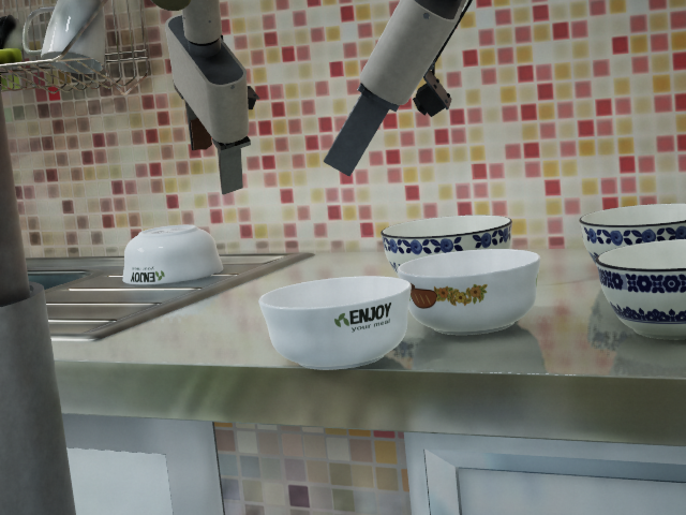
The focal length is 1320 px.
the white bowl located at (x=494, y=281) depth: 1.24 m
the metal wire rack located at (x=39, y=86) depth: 1.96 m
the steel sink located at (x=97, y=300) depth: 1.71 m
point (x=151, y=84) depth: 1.96 m
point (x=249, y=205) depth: 1.92 m
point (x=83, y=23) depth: 1.83 m
